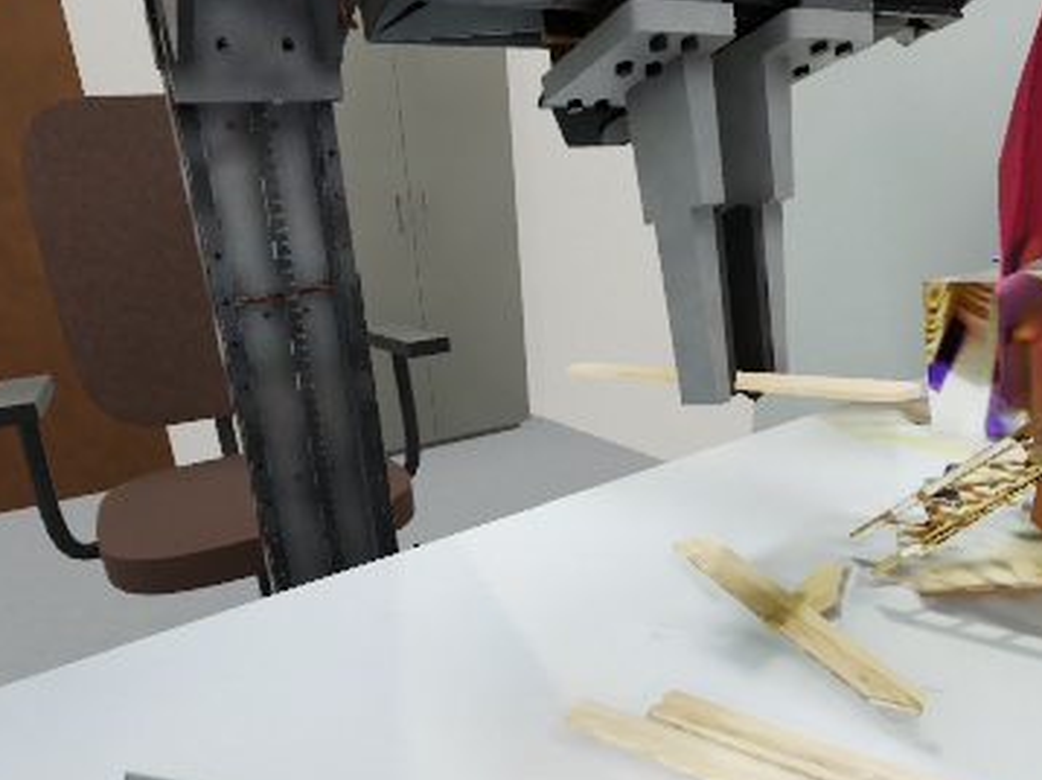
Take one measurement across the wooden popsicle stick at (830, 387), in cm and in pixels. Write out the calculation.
True size ≈ 4.1 cm
Edges: (736, 382), (919, 393)
Apparent size = √((919 - 736)² + (393 - 382)²) = 183 px
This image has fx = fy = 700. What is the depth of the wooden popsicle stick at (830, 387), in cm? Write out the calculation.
Depth = focal length × true size / apparent size = 700 × 4.1 / 183 = 15.7 cm
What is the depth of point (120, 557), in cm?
94.5
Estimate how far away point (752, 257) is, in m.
0.173
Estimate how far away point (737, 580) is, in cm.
29.3
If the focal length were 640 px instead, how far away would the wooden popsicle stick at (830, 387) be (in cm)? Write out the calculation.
Depth = focal length × true size / apparent size = 640 × 4.1 / 183 = 14.3 cm
